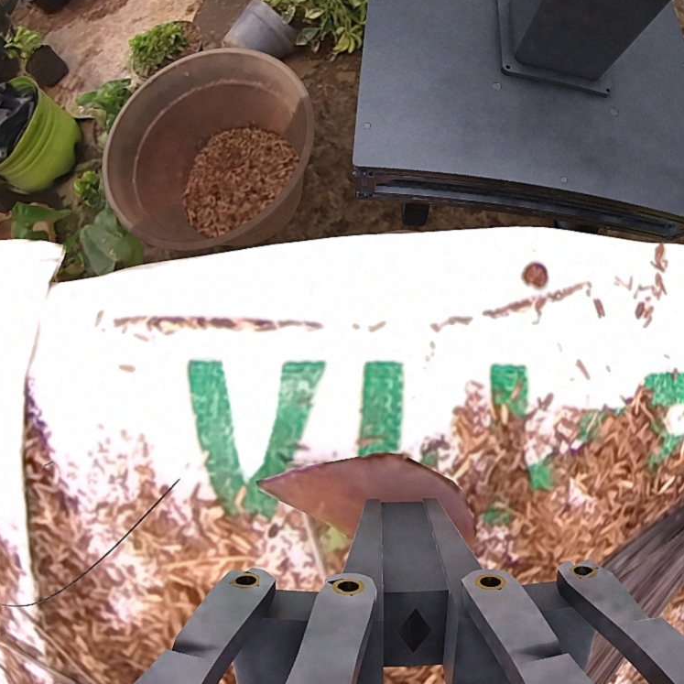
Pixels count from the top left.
- Give me the direct distance from the small black pot at 44,56 to the brown round basin at 241,184. In millimetres, please. Digits only.
= 843
- Give me the direct distance from point 442,22 to point 9,138. In millimetres, please. Digits only.
= 937
- Give me the direct distance from the green bucket at 20,111 to point 538,57. In millimetres, please. Digits only.
= 1057
- Give me the direct distance from point 480,37 to point 469,139. In millimetres, please. Digits only.
= 185
- Give me the direct distance from point 497,608 to point 378,588. In millimetres, please. Digits only.
= 27
- Is the small black pot at 44,56 out past 1900 mm from the camera? (Y/N)
= N.
- What's the distance to point 469,139 from the camera position? In millimetres, please. Digits only.
= 524
